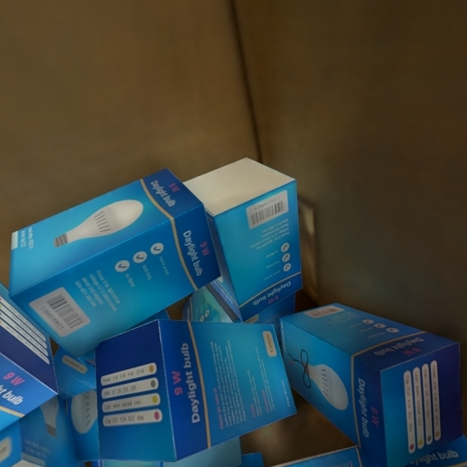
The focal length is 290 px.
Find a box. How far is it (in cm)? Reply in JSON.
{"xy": [163, 225], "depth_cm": 16.2}
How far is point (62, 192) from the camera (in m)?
0.210
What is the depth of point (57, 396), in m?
0.238
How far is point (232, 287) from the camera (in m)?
0.213
